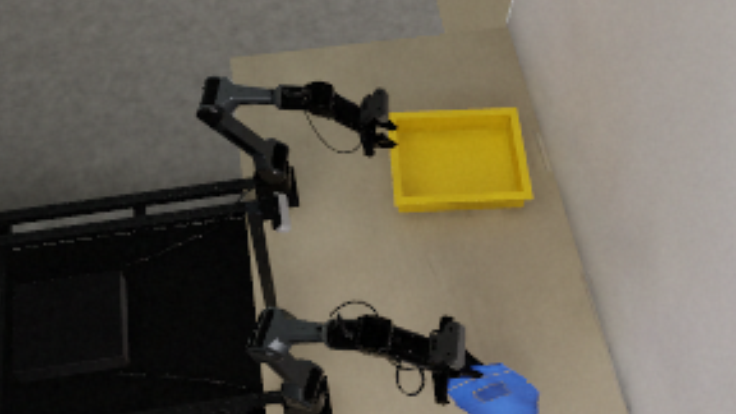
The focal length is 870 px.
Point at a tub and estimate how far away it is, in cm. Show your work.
Location: (458, 144)
Edge pixels: (391, 162), (526, 157)
Size in the image = sqrt((526 - 391)**2 + (162 - 157)**2) = 135 px
Real size ~ 36.3 cm
Distance = focal length * real size / size in the image = 870 * 36.3 / 135 = 233.9 cm
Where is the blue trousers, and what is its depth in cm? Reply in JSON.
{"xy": [512, 405], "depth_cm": 179.7}
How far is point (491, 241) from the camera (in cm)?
230.1
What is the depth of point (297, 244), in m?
2.295
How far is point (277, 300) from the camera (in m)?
2.215
